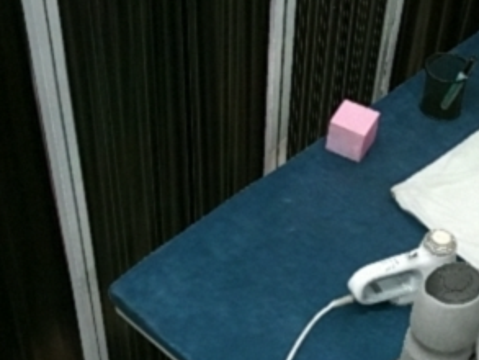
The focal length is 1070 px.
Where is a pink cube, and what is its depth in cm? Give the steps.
Position in the image: (347, 125)
Edge pixels: (343, 155), (361, 106)
Size in the image = sqrt((361 - 343)^2 + (155 - 106)^2) = 52 px
Physical size: about 9.4 cm
Distance from the camera = focal length * physical size / size in the image = 1070 * 9.4 / 52 = 193.4 cm
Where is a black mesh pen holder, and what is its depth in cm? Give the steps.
Position in the image: (432, 103)
Edge pixels: (441, 120), (449, 52)
Size in the image = sqrt((449 - 441)^2 + (120 - 52)^2) = 68 px
Physical size: about 13.0 cm
Distance from the camera = focal length * physical size / size in the image = 1070 * 13.0 / 68 = 204.6 cm
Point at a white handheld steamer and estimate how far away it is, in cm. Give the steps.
Position in the image: (383, 279)
Edge pixels: (359, 301), (457, 247)
Size in the image = sqrt((457 - 359)^2 + (301 - 247)^2) = 112 px
Physical size: about 18.0 cm
Distance from the camera = focal length * physical size / size in the image = 1070 * 18.0 / 112 = 172.0 cm
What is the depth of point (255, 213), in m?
1.862
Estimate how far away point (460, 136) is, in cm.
203.0
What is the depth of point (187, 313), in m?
1.709
